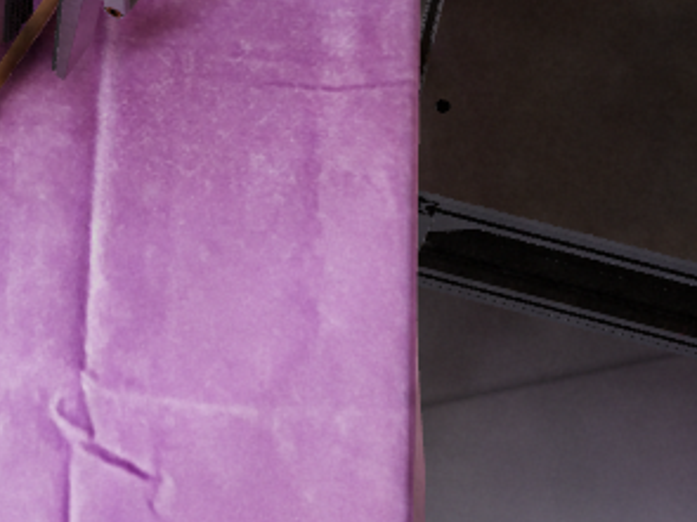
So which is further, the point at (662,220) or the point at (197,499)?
point at (662,220)
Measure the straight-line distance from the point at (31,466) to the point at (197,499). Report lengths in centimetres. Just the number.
6.7
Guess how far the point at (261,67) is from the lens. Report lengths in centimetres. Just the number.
92.4
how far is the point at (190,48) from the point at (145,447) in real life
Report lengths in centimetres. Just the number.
17.7
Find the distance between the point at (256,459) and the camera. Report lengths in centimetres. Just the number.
86.9
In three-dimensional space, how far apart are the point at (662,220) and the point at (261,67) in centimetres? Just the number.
51.0
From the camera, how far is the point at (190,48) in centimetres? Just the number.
92.3
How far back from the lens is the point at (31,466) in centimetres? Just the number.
85.6
